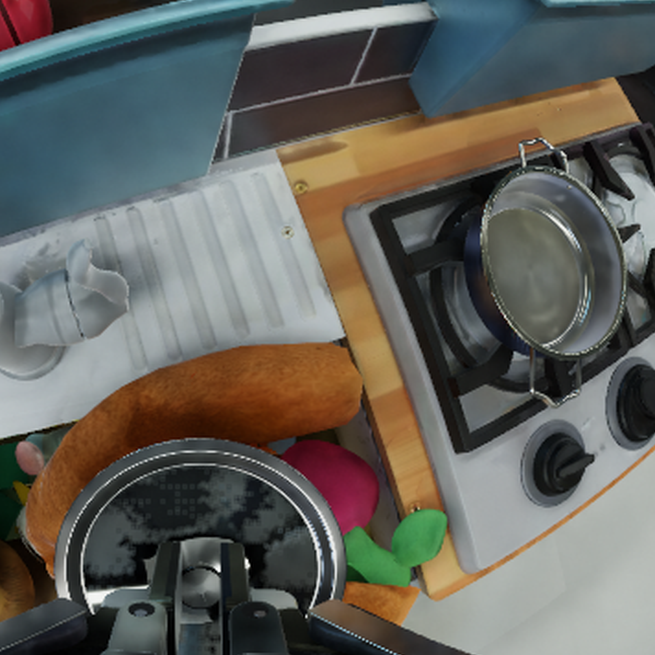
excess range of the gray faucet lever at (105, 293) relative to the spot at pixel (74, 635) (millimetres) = 89
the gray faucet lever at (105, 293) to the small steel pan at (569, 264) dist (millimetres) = 246
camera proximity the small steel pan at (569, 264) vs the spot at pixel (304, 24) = spot at pixel (304, 24)
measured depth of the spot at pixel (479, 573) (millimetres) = 271
